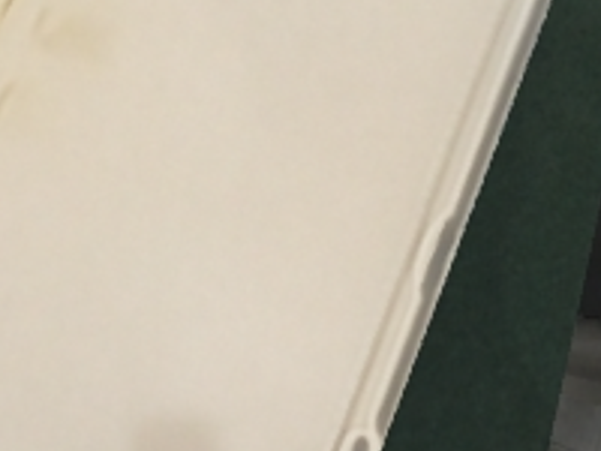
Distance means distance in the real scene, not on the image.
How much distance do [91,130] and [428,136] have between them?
0.082 meters

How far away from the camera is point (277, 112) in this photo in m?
0.191

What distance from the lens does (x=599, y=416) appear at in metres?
0.790

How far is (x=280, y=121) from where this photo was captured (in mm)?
190

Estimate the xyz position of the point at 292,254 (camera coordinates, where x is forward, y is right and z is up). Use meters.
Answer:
(0.186, -0.003, -0.007)

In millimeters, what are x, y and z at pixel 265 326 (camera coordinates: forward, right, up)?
(183, -10, -23)

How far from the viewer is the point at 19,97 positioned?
0.188m

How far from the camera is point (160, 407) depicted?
17.9 cm

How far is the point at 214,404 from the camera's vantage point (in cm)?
18.0

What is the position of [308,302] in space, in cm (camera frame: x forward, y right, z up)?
(18.4, 0.0, -1.8)

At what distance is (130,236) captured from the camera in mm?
184

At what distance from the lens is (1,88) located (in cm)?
18.8

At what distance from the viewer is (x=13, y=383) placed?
0.584 feet
